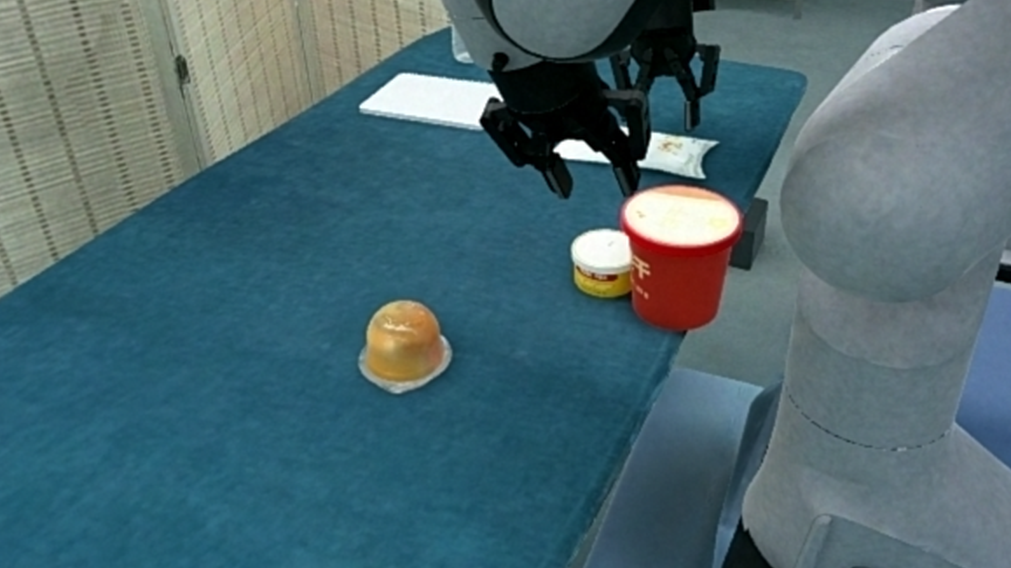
**Could you tell me the width of the small orange snack cup?**
87 millimetres

